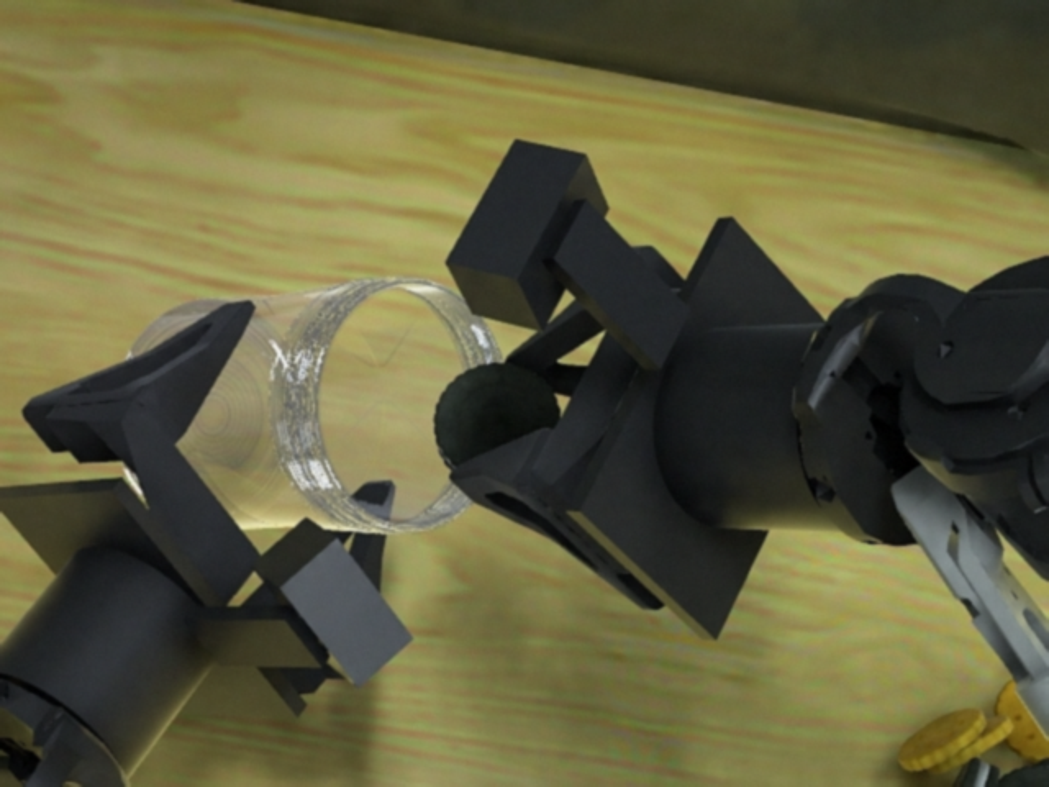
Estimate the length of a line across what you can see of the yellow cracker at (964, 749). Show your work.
Actual size ≈ 3.4 cm
Endpoints: (931, 772), (1009, 719)
Size in the image = √((1009 - 931)² + (772 - 719)²) = 94 px
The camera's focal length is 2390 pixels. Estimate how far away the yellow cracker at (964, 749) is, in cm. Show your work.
Depth = focal length × actual size / size in the image = 2390 × 3.4 / 94 = 86.4 cm
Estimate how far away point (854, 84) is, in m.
0.96
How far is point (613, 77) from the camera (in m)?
0.99
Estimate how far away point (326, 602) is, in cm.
69.1
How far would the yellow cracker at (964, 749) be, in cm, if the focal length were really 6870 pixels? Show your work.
Depth = focal length × actual size / size in the image = 6870 × 3.4 / 94 = 248.5 cm
